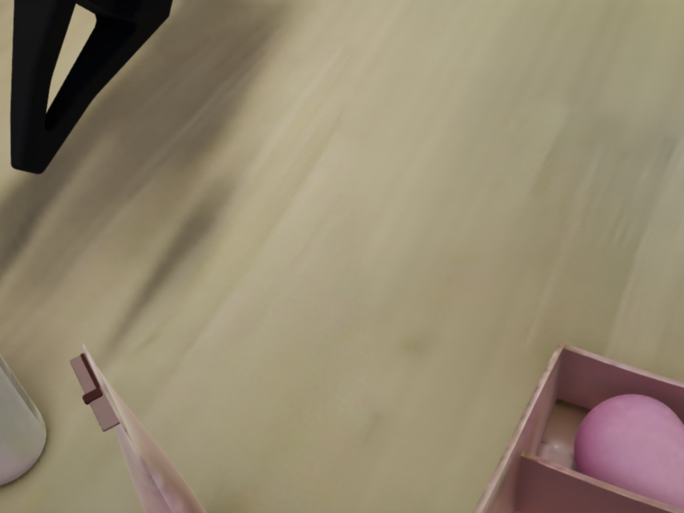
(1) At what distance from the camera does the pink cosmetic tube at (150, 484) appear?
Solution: around 0.263 m
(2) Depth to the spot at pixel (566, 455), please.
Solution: around 0.370 m
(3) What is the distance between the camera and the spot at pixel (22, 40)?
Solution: around 0.303 m
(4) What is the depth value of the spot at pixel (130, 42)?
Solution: around 0.339 m
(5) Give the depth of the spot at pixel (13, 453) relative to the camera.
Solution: around 0.379 m
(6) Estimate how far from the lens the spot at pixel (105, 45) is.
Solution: around 0.338 m
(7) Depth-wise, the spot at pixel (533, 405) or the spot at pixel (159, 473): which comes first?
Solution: the spot at pixel (159, 473)
